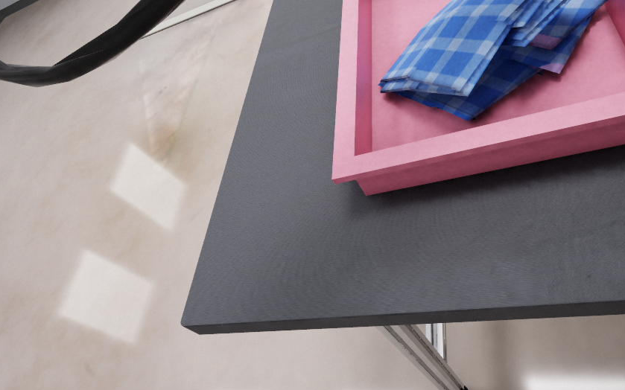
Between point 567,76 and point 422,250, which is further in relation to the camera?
point 567,76

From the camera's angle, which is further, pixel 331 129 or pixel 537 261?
pixel 331 129

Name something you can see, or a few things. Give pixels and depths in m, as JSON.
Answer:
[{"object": "shirt", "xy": [471, 58], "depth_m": 0.404}]

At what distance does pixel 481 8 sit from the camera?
431 millimetres

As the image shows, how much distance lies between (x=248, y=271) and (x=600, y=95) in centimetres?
37.7

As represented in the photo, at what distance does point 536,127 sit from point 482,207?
0.083 metres

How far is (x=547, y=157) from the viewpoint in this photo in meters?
0.394

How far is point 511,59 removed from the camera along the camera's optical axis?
1.517ft

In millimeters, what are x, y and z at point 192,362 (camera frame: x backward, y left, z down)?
(-1593, 422, 589)

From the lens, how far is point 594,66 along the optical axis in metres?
0.424

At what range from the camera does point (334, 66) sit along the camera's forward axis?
23.96 inches

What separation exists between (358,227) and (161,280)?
5.328 ft

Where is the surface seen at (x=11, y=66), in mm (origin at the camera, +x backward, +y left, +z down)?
(-140, 93, -40)

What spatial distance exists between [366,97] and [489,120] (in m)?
0.136

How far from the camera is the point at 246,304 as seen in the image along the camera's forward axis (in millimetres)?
455

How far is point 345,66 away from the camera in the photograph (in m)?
0.506

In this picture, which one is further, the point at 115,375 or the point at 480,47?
the point at 115,375

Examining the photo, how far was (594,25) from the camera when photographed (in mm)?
450
